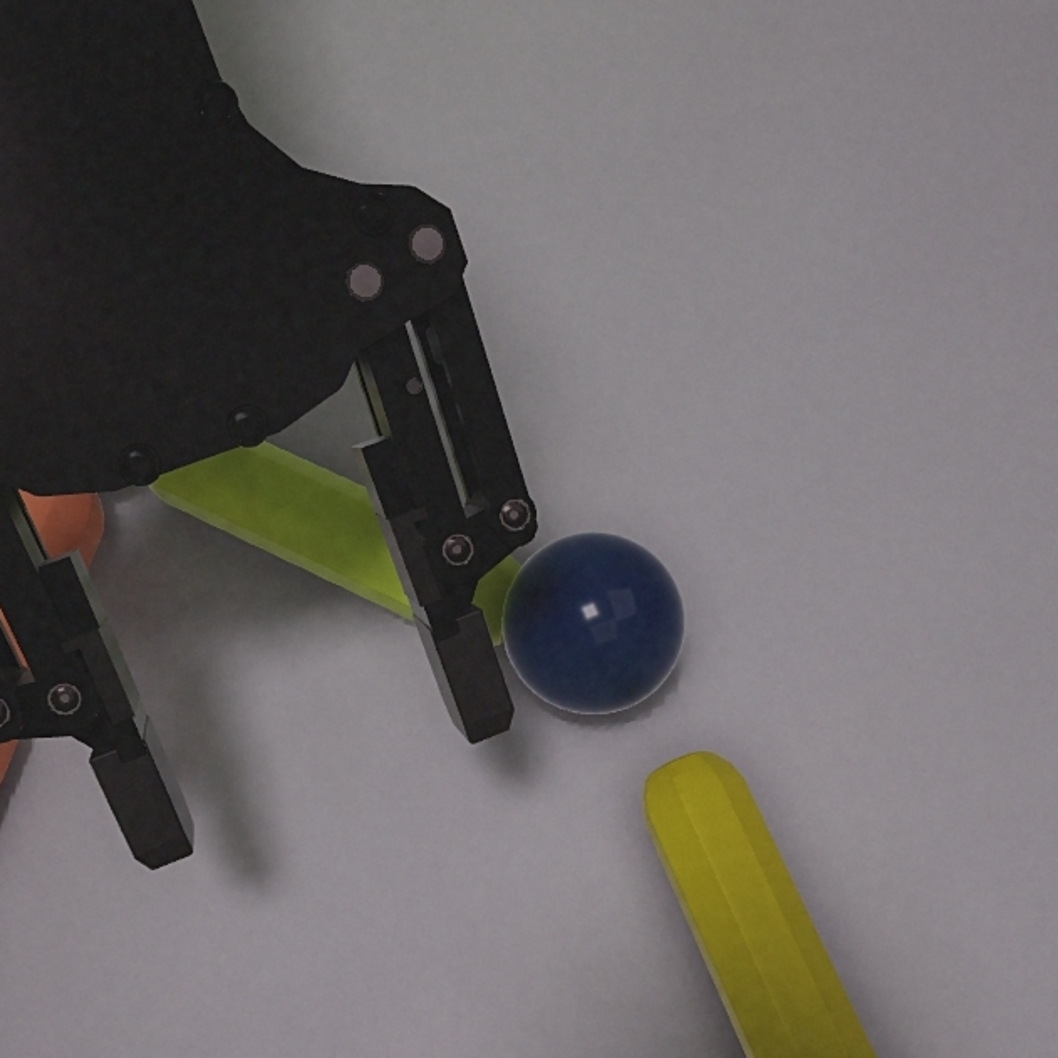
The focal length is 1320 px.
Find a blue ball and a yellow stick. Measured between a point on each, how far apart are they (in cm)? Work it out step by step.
Blue ball: pixel (602, 649), depth ≈ 23.0 cm
Yellow stick: pixel (772, 948), depth ≈ 22.0 cm
Gap in the image plane ≈ 5.7 cm
Depth gap = 23.0 - 22.0 = 1.0 cm
Distance = sqrt(gap in the image plane^2 + depth gap^2) = sqrt(5.7^2 + 1.0^2) = 5.8 cm
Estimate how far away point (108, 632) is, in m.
0.197
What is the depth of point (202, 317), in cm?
18.0
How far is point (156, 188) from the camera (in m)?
0.176
